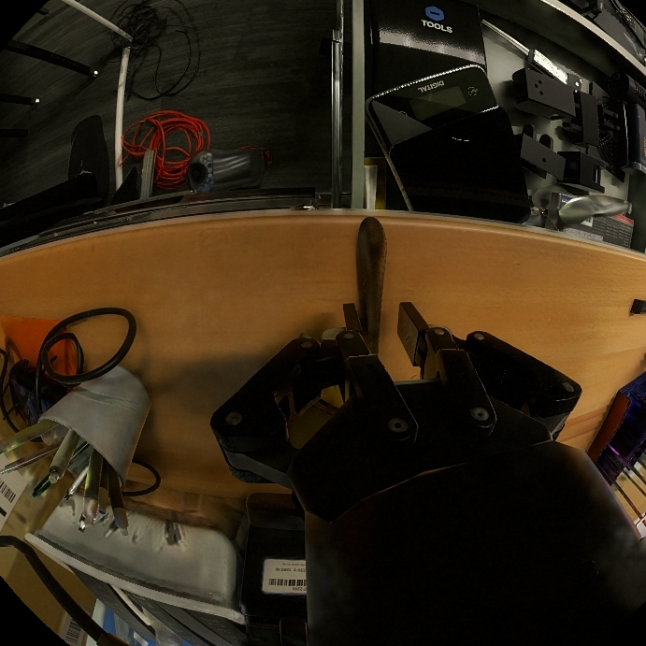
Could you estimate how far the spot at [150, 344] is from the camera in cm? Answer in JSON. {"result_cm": 19.6}
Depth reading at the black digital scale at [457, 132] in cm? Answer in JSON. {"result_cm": 21.9}
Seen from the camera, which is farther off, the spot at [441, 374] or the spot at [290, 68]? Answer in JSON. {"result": "spot at [290, 68]"}
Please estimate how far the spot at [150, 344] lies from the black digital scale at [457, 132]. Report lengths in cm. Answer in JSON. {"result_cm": 33.0}
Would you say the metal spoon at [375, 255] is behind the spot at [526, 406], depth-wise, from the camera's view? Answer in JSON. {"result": true}
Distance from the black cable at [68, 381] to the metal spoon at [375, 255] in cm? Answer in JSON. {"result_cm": 21.1}
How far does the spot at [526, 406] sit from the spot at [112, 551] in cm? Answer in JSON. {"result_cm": 36.1}
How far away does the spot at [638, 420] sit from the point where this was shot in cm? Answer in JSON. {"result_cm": 22.6}
